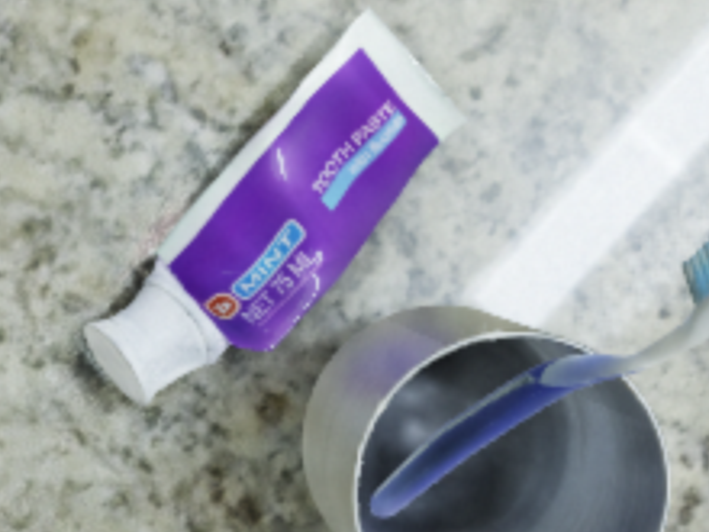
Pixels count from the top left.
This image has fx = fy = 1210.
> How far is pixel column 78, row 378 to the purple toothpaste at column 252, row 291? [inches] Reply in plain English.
Pixel column 78, row 378 and the purple toothpaste at column 252, row 291 sit about 2.5 in from each other.
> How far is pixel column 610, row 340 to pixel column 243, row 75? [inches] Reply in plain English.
Pixel column 610, row 340 and pixel column 243, row 75 sit about 5.9 in from each other.
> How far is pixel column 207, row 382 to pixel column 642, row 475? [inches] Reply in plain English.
Pixel column 207, row 382 and pixel column 642, row 475 sit about 5.7 in from each other.
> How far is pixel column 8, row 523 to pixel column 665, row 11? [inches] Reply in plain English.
Pixel column 8, row 523 and pixel column 665, row 11 sit about 10.7 in from each other.
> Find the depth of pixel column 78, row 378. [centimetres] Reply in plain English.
From the viewpoint of this photo, pixel column 78, row 378 is 38.7 cm away.
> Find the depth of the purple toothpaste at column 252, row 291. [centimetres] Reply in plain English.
The depth of the purple toothpaste at column 252, row 291 is 38.2 cm.
